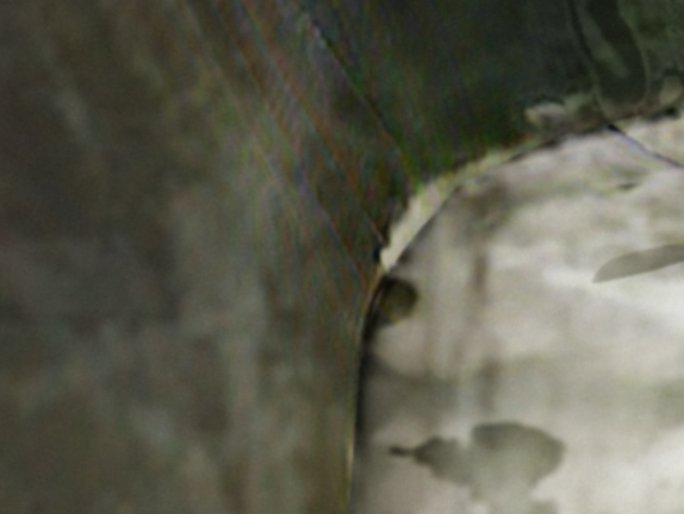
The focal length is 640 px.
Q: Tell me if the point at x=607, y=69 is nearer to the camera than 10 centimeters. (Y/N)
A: N
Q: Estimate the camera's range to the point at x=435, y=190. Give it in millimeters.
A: Approximately 228 millimeters
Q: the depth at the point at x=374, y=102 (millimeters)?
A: Approximately 199 millimeters
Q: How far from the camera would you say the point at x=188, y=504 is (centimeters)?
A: Approximately 9.8 centimeters
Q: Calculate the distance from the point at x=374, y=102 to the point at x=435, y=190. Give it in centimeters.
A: Approximately 4.5 centimeters
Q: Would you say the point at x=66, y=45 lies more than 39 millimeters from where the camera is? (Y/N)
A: Y
